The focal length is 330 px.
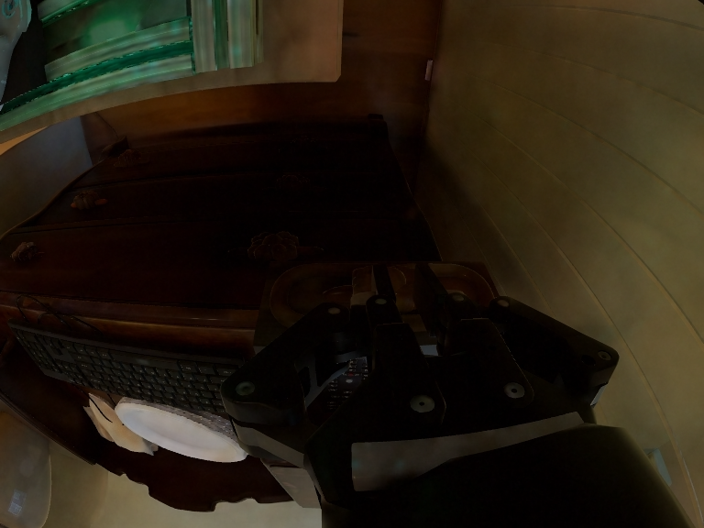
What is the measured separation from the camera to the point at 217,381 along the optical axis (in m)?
0.357

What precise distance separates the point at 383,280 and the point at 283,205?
477 mm

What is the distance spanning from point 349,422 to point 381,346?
2.6 centimetres

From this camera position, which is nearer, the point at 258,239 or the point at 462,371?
the point at 462,371

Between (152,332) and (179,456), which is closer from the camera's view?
(152,332)

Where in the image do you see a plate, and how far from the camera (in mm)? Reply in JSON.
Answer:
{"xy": [180, 429], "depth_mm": 484}

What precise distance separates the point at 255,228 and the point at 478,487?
47.7 centimetres

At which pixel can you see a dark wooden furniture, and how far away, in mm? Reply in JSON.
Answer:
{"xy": [181, 165], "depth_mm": 749}

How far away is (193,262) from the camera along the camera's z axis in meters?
0.411

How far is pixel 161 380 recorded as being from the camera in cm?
36.1

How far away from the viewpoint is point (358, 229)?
0.480m

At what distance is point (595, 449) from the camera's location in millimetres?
34

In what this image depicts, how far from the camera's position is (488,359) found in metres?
0.085

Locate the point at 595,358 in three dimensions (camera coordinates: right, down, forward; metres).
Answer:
(0.081, 0.031, 0.084)

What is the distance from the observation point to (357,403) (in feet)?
0.262

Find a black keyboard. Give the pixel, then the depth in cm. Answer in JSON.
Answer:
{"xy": [85, 354], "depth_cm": 33.5}

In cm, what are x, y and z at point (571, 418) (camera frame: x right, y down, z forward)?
(5.6, 3.9, 6.4)

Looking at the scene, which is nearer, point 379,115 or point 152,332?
point 152,332

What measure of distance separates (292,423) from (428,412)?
0.036 metres

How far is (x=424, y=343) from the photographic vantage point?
0.668ft
